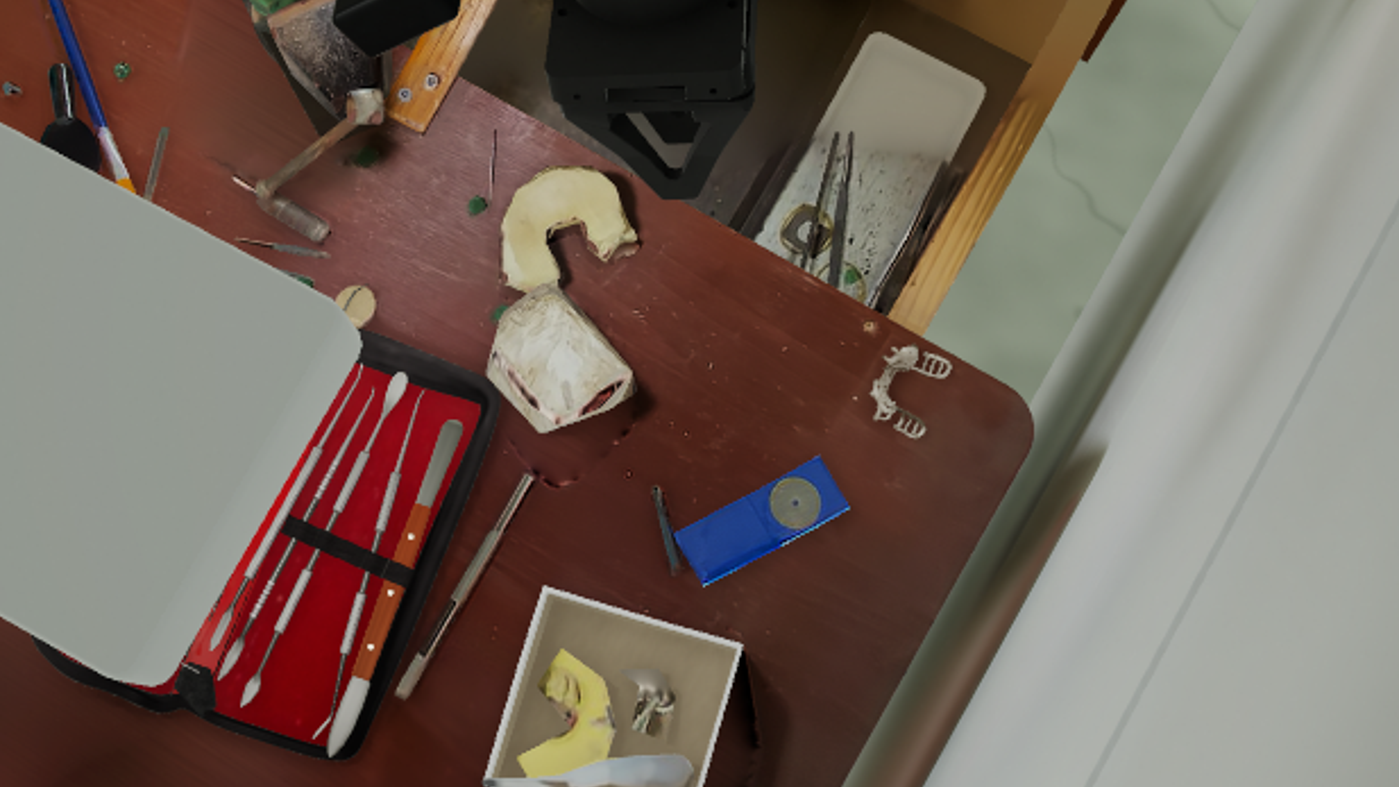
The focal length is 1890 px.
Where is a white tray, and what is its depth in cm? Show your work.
Position in the image: (912, 107)
Edges: (814, 132), (931, 198)
Size in pixels = sqrt((931 - 814)**2 + (198 - 132)**2) = 134 px
Real size ~ 8.2 cm
Depth = focal length * real size / size in pixels = 1890 * 8.2 / 134 = 115.7 cm
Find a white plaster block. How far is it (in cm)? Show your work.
Position in the image: (543, 382)
Edges: (507, 310), (594, 414)
Size in pixels = sqrt((594 - 507)**2 + (414 - 310)**2) = 136 px
Real size ~ 7.0 cm
Depth = focal length * real size / size in pixels = 1890 * 7.0 / 136 = 97.3 cm
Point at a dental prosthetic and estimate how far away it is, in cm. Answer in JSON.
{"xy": [894, 364], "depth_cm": 94.3}
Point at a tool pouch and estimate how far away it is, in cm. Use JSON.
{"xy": [452, 393], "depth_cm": 95.0}
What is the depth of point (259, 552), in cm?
93.3
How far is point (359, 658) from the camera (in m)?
0.918
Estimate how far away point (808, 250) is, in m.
1.136
